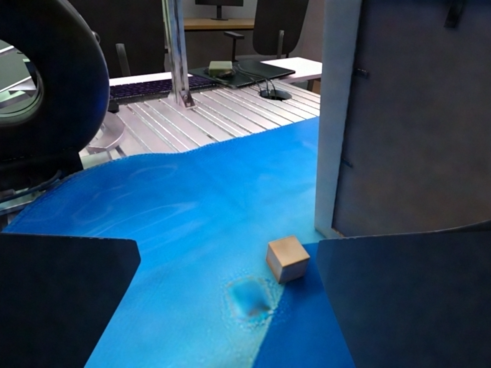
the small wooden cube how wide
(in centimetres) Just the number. 4.1
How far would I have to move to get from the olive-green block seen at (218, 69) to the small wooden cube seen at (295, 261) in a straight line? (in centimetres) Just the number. 71.9
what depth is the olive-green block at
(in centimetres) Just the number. 79.2
